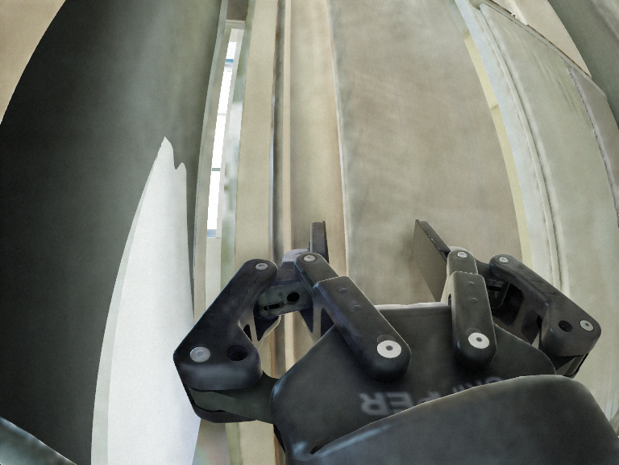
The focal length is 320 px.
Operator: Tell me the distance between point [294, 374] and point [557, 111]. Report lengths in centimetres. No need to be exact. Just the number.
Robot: 43
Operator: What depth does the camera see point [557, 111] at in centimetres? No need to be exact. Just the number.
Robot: 29
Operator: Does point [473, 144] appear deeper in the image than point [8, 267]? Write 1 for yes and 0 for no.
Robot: 1
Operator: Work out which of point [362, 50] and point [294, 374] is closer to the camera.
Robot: point [294, 374]
